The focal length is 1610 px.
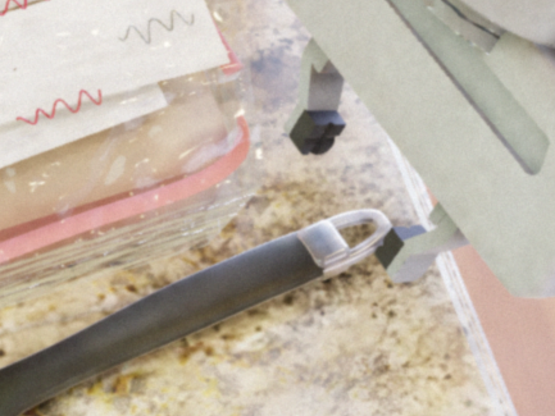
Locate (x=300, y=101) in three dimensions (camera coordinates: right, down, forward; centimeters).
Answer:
(1.0, -4.4, 66.7)

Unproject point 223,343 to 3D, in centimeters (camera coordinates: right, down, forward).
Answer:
(-2.2, 5.6, 65.9)

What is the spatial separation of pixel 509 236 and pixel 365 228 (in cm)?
12.8

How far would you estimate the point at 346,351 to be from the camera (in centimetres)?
65.8

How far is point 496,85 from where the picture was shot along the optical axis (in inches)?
22.84

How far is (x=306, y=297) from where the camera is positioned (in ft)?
2.208

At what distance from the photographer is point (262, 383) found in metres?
0.648

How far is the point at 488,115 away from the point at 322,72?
96 mm

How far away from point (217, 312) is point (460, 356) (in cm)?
10.2

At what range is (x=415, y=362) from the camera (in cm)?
65.6

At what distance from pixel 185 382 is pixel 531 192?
0.168 metres

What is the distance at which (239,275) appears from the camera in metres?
0.660

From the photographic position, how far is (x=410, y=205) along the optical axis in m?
0.703

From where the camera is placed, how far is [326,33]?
0.640 metres

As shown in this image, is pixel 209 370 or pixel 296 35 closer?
pixel 209 370
